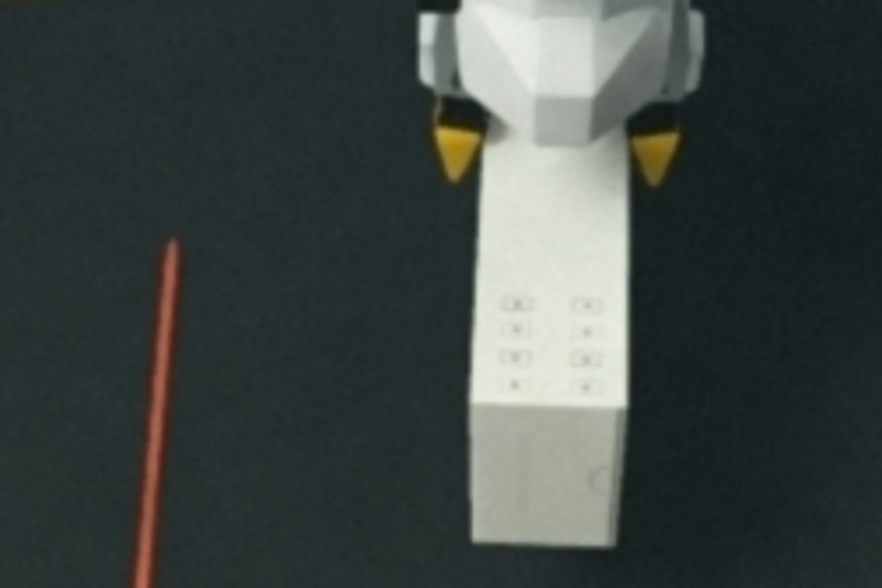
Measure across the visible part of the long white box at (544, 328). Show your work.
Physical span: about 5.9 cm
Edge pixels: (476, 328), (625, 330)
Span in the image = sqrt((625 - 476)^2 + (330 - 328)^2) = 149 px
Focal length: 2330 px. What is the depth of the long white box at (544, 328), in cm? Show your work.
Distance = focal length * physical span / span in the image = 2330 * 5.9 / 149 = 92.3 cm
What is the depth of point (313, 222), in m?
1.229
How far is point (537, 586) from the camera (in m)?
1.087
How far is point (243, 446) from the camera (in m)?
1.148
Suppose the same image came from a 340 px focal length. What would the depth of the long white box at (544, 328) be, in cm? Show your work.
Distance = focal length * physical span / span in the image = 340 * 5.9 / 149 = 13.5 cm
